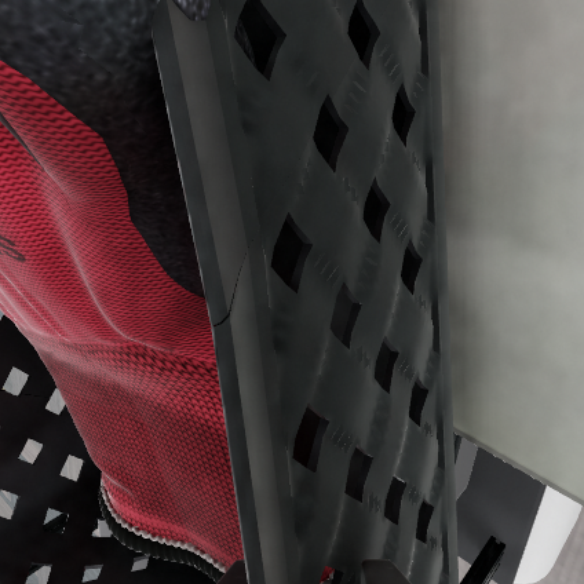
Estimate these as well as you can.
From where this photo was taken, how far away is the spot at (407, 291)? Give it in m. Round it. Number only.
0.10
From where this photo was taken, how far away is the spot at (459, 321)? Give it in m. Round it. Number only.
0.13
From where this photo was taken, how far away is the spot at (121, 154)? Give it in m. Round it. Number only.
0.06
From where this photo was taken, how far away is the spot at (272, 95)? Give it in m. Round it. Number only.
0.06
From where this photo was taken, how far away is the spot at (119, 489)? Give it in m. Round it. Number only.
0.17
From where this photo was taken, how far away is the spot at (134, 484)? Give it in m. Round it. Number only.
0.16
